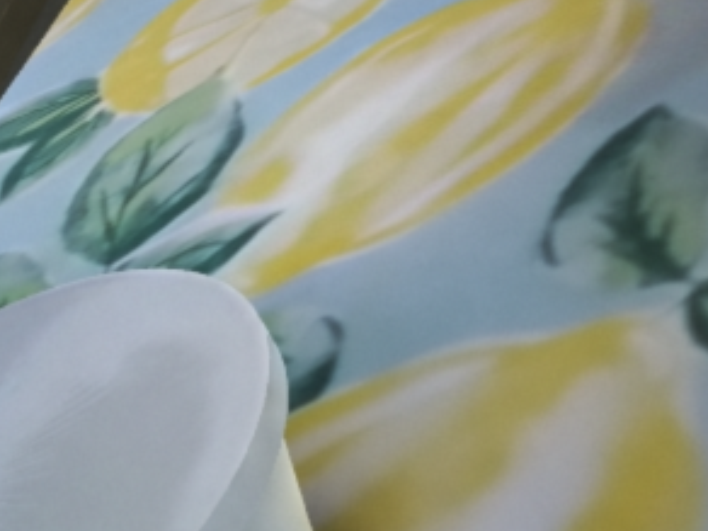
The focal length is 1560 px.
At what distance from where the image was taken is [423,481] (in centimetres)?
17.0

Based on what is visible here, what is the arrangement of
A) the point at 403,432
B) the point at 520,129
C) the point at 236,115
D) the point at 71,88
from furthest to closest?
1. the point at 71,88
2. the point at 236,115
3. the point at 520,129
4. the point at 403,432

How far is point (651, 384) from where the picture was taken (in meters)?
0.167

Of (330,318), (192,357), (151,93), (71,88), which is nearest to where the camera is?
(192,357)

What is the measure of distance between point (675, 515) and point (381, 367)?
52 millimetres

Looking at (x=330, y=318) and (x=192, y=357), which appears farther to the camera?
(x=330, y=318)

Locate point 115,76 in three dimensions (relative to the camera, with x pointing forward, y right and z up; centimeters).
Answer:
(33.6, -5.2, 4.1)

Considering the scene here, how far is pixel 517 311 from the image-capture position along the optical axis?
19.0 centimetres

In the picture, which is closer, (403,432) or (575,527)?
(575,527)

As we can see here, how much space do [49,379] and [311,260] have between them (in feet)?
0.233

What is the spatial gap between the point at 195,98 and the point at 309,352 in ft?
0.362

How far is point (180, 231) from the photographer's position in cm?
25.4

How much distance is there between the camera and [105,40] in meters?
0.361

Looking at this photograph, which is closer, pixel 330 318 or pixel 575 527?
pixel 575 527

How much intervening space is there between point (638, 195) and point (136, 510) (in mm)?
91

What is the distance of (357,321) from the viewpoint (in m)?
0.205

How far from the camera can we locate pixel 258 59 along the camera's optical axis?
0.303 m

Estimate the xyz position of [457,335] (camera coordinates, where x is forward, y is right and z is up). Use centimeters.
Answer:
(19.1, 1.2, -0.9)

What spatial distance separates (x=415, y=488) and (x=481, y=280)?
38mm

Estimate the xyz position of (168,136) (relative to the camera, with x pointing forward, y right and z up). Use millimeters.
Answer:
(292, -35, 24)

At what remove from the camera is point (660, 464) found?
0.156 meters

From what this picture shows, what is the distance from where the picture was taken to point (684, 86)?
0.218m

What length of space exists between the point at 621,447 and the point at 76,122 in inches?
7.46
